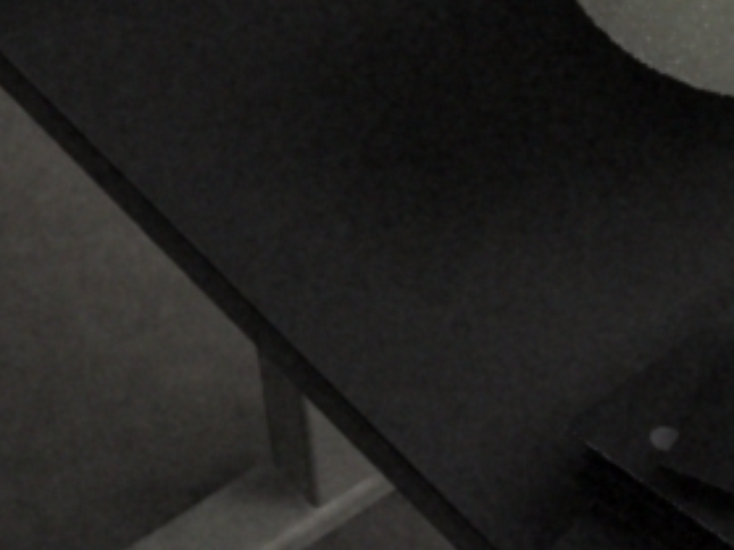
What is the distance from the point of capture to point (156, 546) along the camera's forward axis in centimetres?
169.9

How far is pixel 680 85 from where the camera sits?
2.800ft

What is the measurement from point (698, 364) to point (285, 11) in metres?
0.24

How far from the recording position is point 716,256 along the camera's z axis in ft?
2.62

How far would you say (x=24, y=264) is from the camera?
192.3cm

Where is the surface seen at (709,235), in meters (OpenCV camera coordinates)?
(0.115, -0.013, 0.806)

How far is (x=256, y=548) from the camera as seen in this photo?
5.554ft

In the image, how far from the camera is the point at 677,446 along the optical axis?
70.2 cm

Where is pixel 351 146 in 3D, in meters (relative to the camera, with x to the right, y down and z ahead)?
(-0.005, -0.045, 0.843)

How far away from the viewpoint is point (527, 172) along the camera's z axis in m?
0.83

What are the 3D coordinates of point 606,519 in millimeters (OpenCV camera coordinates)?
(71, 73, 714)

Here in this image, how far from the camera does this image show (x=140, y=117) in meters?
0.86

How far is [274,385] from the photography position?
5.403 feet
